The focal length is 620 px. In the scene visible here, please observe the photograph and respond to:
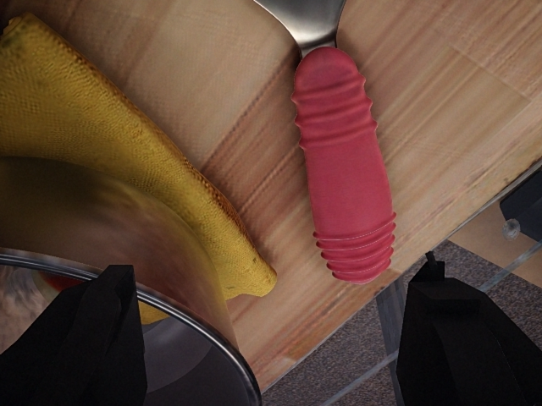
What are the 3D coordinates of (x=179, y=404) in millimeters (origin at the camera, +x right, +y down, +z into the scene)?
(-28, 62, 191)

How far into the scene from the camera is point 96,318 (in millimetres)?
88

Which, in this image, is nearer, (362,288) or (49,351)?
(49,351)

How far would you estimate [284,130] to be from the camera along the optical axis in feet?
0.53

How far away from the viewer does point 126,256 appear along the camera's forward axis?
0.419ft

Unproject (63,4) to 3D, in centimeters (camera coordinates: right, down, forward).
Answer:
(-4.6, -4.4, 13.8)

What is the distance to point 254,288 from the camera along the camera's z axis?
0.612 feet

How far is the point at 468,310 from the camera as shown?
0.285 ft

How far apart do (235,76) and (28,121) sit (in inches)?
1.95

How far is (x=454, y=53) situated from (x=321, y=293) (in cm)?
9.3

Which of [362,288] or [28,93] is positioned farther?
[362,288]

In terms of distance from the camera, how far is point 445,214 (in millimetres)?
185

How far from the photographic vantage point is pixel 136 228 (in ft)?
0.46

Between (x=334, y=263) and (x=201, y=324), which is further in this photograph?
(x=334, y=263)

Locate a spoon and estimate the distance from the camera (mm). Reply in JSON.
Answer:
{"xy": [355, 151], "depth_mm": 150}

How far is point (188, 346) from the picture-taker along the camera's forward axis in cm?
19.7

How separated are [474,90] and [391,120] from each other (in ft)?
0.07

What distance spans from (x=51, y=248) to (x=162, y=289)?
0.02m
